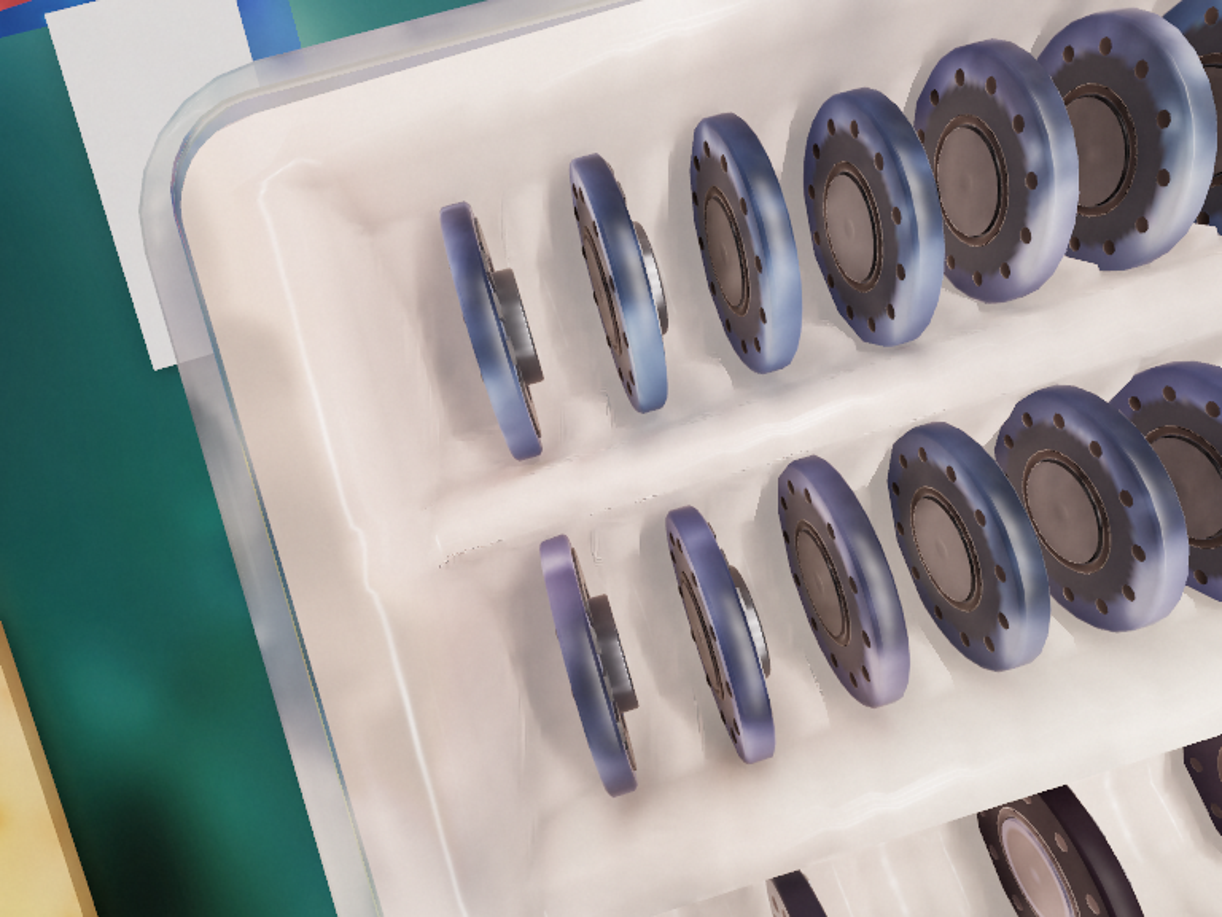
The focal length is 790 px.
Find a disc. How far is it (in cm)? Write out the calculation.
Position in the image: (871, 252)
Edges: (849, 90), (900, 343)
Size in the image = √((900 - 849)² + (343 - 90)²) = 258 px
Actual size ≈ 3.9 cm
Distance = focal length × actual size / size in the image = 790 × 3.9 / 258 = 11.9 cm
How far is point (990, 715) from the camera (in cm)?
12.1
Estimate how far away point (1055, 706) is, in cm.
11.9
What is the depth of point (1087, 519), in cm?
12.6
